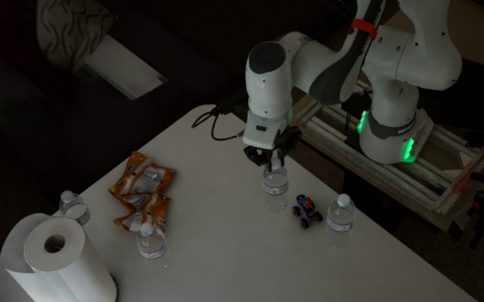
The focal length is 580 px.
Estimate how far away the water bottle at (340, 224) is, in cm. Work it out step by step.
Real size ≈ 5.9 cm
Edges: (327, 222), (352, 226)
Size in the image = sqrt((352 - 327)^2 + (226 - 222)^2) = 25 px
Distance from the camera = focal length * real size / size in the image = 580 * 5.9 / 25 = 136.9 cm
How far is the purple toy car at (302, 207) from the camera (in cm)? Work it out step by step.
Real size ≈ 7.4 cm
Edges: (296, 197), (312, 221)
Size in the image = sqrt((312 - 296)^2 + (221 - 197)^2) = 29 px
Distance from the camera = focal length * real size / size in the image = 580 * 7.4 / 29 = 148.0 cm
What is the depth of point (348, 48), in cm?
108.5
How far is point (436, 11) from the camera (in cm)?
124.7
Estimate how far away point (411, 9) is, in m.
1.254
